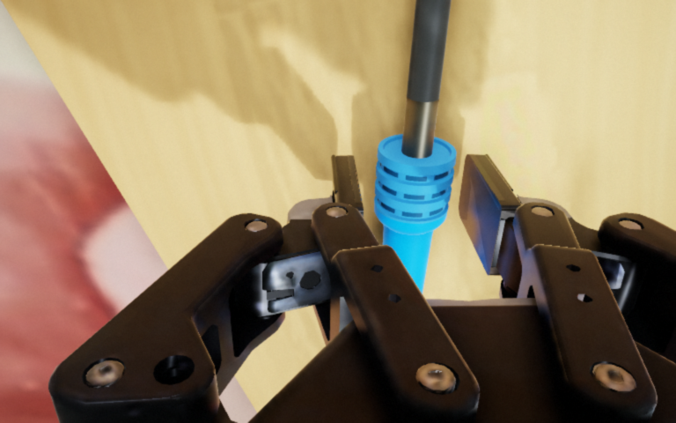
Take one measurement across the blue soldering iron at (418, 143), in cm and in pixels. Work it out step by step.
Physical size ≈ 2.2 cm
Opposite edges: (384, 138), (454, 149)
Size in pixels = √((454 − 384)² + (149 − 138)²) = 71 px
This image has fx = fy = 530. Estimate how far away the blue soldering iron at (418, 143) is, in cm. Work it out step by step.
Distance = focal length × physical size / size in pixels = 530 × 2.2 / 71 = 16.4 cm
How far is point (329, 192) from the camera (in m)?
0.182
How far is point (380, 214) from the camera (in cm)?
16.7
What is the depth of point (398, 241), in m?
0.171
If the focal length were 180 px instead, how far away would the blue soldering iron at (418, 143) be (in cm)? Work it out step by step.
Distance = focal length × physical size / size in pixels = 180 × 2.2 / 71 = 5.6 cm
